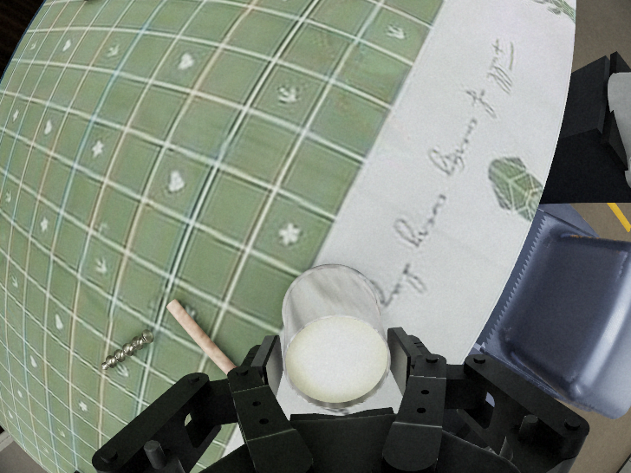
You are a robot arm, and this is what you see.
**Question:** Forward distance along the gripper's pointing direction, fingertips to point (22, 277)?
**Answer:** 70 mm

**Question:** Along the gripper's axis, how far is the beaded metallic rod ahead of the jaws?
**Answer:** 62 mm

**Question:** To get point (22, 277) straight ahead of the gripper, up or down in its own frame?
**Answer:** up

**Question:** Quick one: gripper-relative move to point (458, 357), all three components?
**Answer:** right 110 mm, then down 44 mm, then forward 70 mm

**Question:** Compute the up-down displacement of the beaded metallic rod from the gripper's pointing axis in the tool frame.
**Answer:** down 39 mm

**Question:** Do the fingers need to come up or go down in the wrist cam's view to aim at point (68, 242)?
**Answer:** up

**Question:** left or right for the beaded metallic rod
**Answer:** left

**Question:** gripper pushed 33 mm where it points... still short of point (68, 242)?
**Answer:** yep

